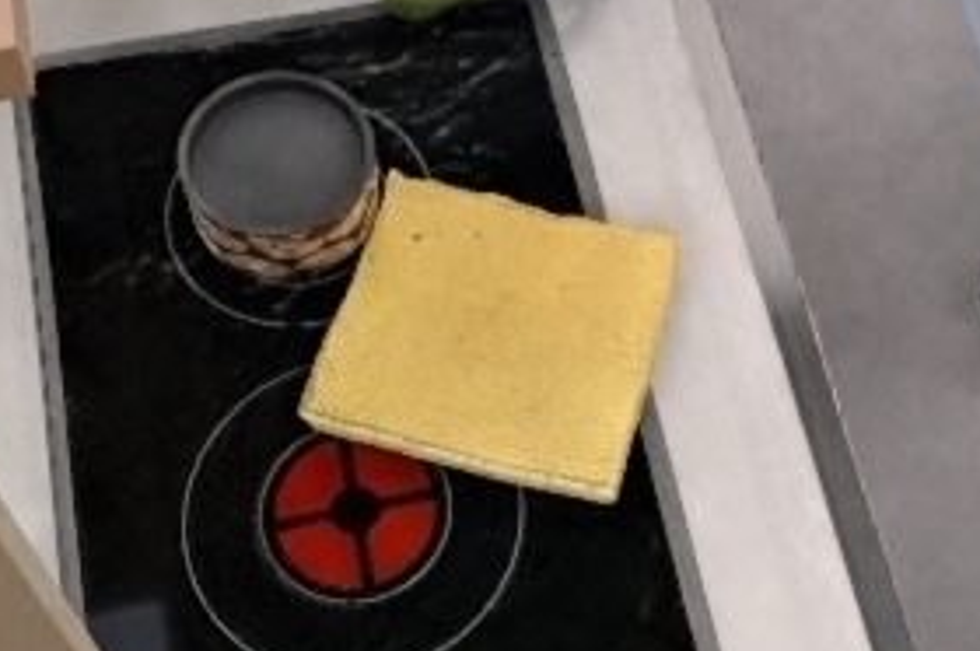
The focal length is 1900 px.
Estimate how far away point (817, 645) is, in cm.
60.4
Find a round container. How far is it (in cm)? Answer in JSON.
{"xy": [299, 173], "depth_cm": 63.6}
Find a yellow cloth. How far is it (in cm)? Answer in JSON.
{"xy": [551, 344], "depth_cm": 63.0}
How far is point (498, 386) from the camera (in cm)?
62.0
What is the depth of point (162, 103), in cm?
67.4
